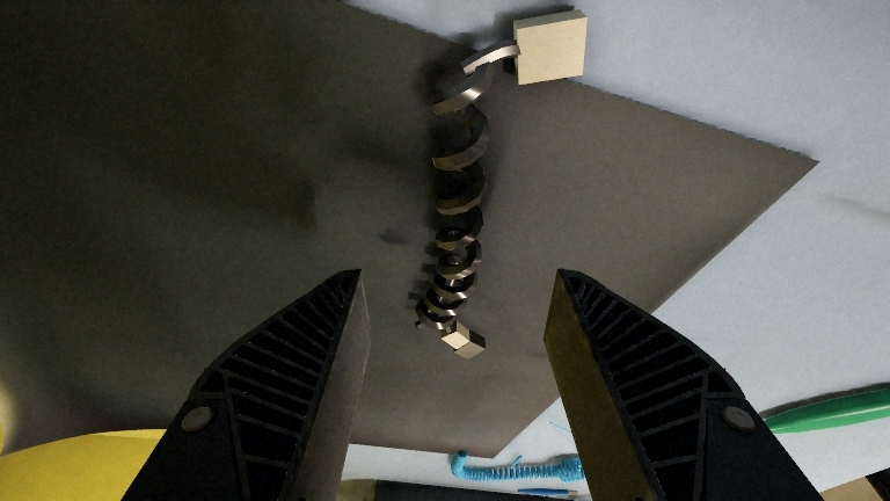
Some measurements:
Input: fingers to the dark coiled cable how far
Output: 0.073 m.
Input: fingers to pixel 420,174 how far
Output: 0.040 m.
Input: fingers to pixel 539,100 how far
Output: 0.063 m.
Input: fingers to pixel 387,496 how far
Output: 0.308 m.
